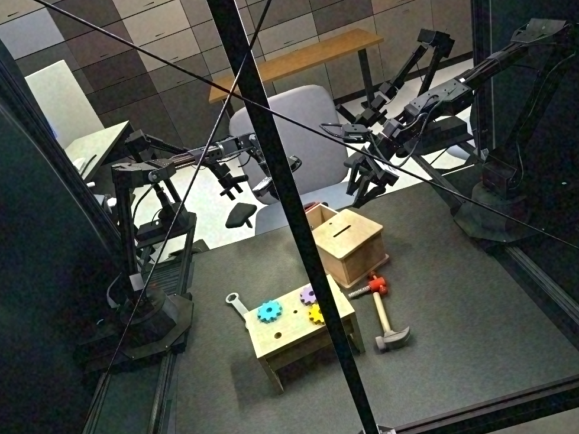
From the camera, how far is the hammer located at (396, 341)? 789 mm.
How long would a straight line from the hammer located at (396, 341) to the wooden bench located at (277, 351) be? 244 mm.
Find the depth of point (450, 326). 810 mm.
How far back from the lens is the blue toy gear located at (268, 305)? 819 mm.
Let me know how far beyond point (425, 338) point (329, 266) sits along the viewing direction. 214 mm.
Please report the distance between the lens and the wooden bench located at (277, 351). 736 mm.
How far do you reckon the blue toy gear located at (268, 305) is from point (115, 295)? 659 mm.
